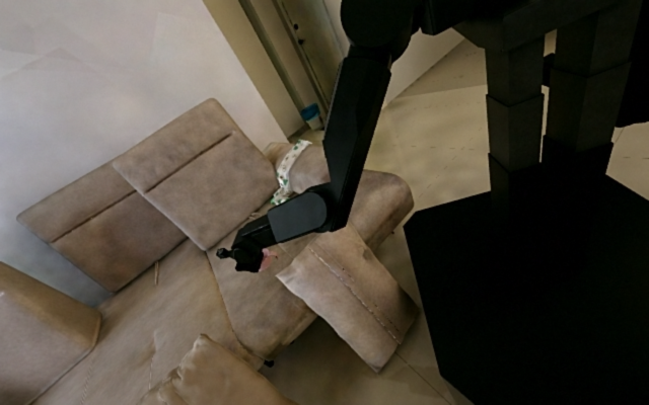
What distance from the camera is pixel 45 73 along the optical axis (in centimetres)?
115.2

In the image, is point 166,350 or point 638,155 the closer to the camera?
point 166,350

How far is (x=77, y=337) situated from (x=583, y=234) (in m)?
1.75

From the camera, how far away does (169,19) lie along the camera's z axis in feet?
4.47

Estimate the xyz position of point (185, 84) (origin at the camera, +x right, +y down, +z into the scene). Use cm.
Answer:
(-90.0, -76.3, 147.7)

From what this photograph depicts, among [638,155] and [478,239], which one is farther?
[638,155]

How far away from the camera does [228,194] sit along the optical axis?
1193 millimetres

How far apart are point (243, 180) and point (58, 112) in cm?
103.7

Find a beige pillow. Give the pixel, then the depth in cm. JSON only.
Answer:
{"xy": [386, 309], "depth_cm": 75.0}

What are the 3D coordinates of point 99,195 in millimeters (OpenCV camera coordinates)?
(-1238, -36, 1261)

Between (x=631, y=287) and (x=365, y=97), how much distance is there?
2.270ft

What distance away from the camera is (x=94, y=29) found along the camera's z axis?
1209mm

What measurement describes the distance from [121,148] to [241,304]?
1304 mm

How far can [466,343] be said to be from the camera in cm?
54.2

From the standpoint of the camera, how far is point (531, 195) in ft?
1.44

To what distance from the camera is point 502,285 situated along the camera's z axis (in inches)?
23.52

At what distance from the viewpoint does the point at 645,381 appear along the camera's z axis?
15.58 inches

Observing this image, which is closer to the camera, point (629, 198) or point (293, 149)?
point (629, 198)
